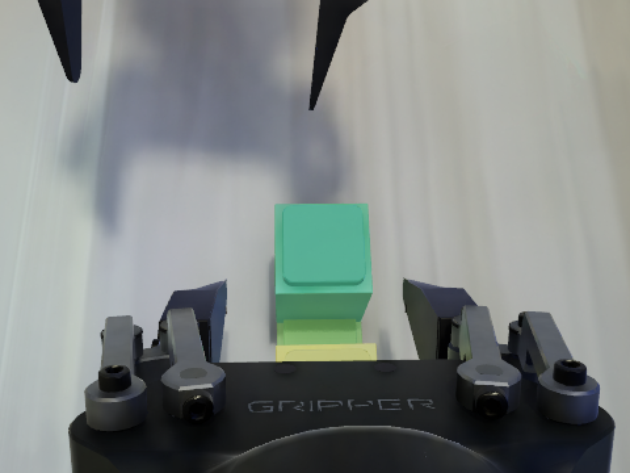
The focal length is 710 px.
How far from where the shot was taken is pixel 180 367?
0.13 m

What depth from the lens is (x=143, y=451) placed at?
11.1cm

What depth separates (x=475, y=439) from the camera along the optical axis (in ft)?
0.38

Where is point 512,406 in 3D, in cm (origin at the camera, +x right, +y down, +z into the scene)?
(3.4, 2.9, 12.3)

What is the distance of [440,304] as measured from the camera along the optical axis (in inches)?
7.37

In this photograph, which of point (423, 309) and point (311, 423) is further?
point (423, 309)

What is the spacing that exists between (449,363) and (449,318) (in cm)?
3.3

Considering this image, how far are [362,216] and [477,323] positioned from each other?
0.09 metres

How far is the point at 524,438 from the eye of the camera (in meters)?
0.12

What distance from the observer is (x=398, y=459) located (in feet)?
0.28

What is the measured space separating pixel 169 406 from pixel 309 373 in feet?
0.10

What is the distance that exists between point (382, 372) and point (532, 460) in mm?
37

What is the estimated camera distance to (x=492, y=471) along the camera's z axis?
9.8cm

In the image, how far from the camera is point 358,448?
0.289 feet

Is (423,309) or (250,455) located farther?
(423,309)

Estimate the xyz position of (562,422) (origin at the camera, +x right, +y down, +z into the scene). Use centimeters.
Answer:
(4.1, 3.1, 11.9)

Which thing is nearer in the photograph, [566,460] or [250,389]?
[566,460]
